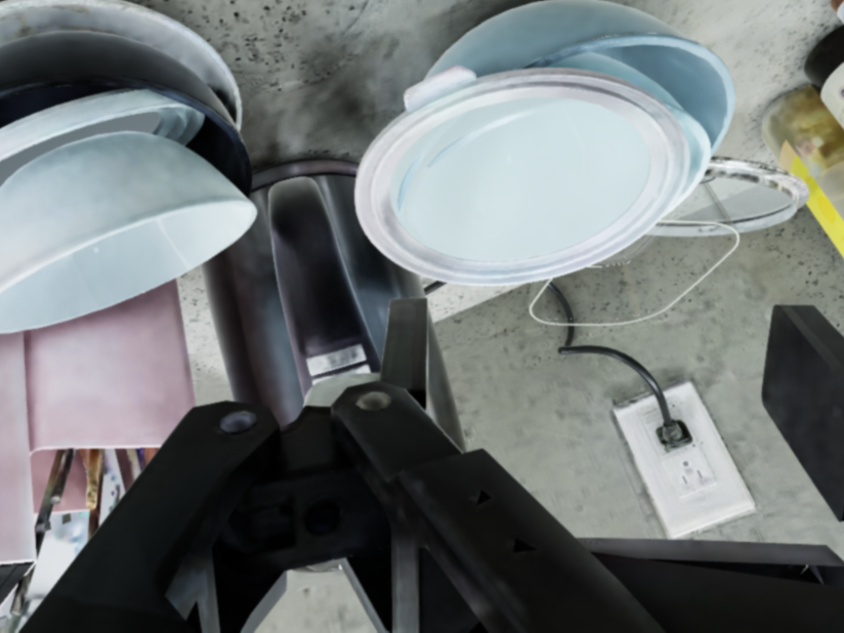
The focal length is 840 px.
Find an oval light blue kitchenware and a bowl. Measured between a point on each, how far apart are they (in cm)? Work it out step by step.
Oval light blue kitchenware: pixel (571, 164), depth: about 47.1 cm
Bowl: pixel (74, 260), depth: about 48.6 cm
Gap across the image: about 28.9 cm
Depth gap = 48.6 - 47.1 = 1.5 cm
Total distance = sqrt(gap across the image^2 + depth gap^2) = sqrt(28.9^2 + 1.5^2) = 28.9 cm
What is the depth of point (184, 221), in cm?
49.6
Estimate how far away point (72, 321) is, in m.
0.500
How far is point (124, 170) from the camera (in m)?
0.390
